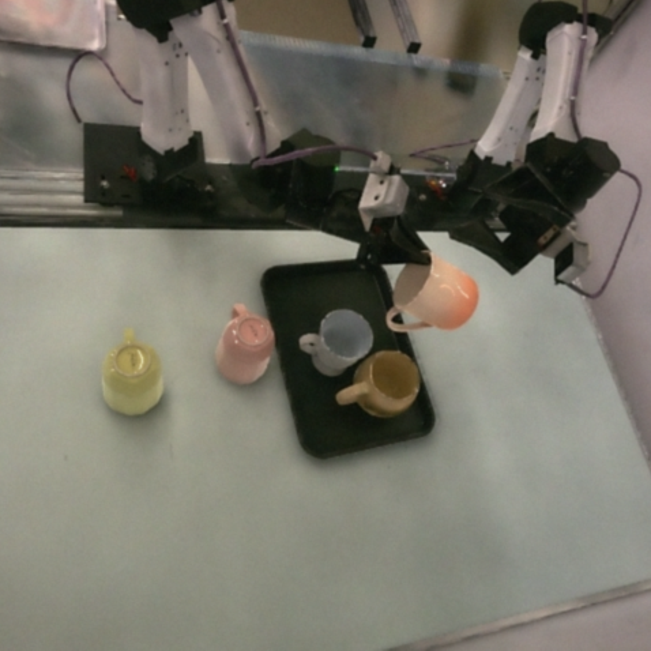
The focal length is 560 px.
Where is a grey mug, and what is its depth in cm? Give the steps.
Location: (354, 331)
Opposite edges: (322, 320), (354, 362)
Span in the image = sqrt((354 - 322)^2 + (362 - 320)^2) = 53 px
Physical span ≈ 8.2 cm
Depth = focal length * physical span / span in the image = 560 * 8.2 / 53 = 86.6 cm
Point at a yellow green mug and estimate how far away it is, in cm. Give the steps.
Location: (139, 380)
Opposite edges: (132, 328), (132, 415)
Span in the image = 415 - 328 = 87 px
Physical span ≈ 12.5 cm
Depth = focal length * physical span / span in the image = 560 * 12.5 / 87 = 80.5 cm
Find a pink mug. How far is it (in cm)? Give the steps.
Location: (245, 353)
Opposite edges: (222, 336), (270, 355)
Span in the image = sqrt((270 - 222)^2 + (355 - 336)^2) = 52 px
Physical span ≈ 7.6 cm
Depth = focal length * physical span / span in the image = 560 * 7.6 / 52 = 81.8 cm
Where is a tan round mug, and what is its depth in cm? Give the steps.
Location: (392, 392)
Opposite edges: (365, 410), (407, 357)
Span in the image = sqrt((407 - 365)^2 + (410 - 357)^2) = 68 px
Physical span ≈ 11.0 cm
Depth = focal length * physical span / span in the image = 560 * 11.0 / 68 = 90.6 cm
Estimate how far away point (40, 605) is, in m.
0.694
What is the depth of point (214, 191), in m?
1.017
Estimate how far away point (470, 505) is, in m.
0.917
